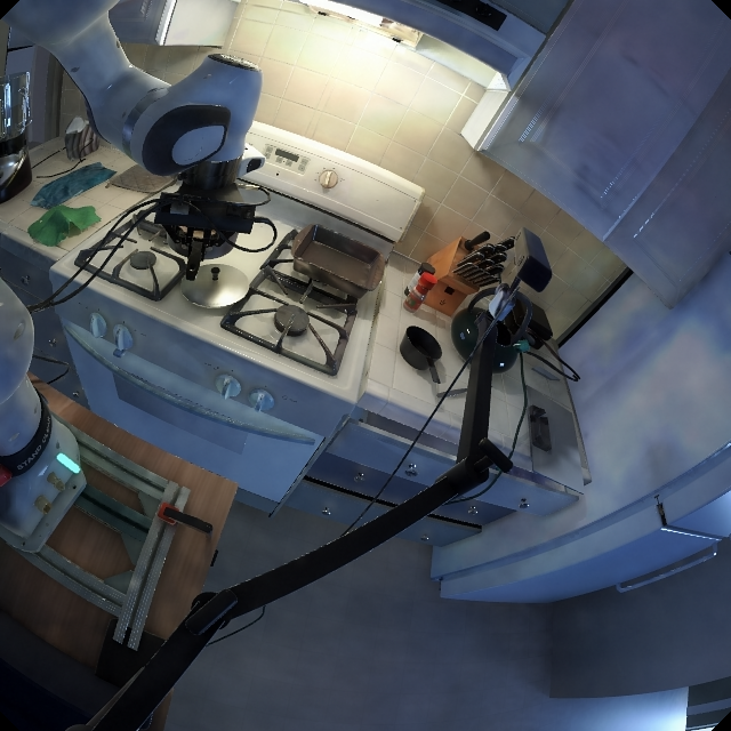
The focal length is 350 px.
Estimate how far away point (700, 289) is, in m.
0.628
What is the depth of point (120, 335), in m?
0.582
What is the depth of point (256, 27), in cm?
61.6
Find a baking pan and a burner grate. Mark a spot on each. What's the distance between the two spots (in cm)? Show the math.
Baking pan: pixel (350, 265), depth ≈ 92.2 cm
Burner grate: pixel (226, 321), depth ≈ 64.1 cm
Offset in the image plane ≈ 29.7 cm
Depth offset = 92.2 - 64.1 = 28.1 cm
Straight-line distance = sqrt(offset in the image plane^2 + depth offset^2) = sqrt(29.7^2 + 28.1^2) = 40.9 cm
